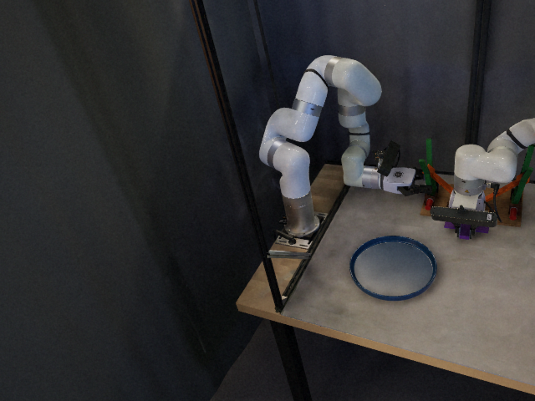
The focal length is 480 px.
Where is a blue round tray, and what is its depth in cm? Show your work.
Location: (390, 264)
Edge pixels: (349, 268), (437, 268)
Size in pixels = 437 - 349 = 88 px
Actual size ≈ 25.3 cm
Depth = focal length × actual size / size in pixels = 480 × 25.3 / 88 = 138.0 cm
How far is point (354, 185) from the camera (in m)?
1.714
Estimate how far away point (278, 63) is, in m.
1.967
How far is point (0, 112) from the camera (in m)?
1.117
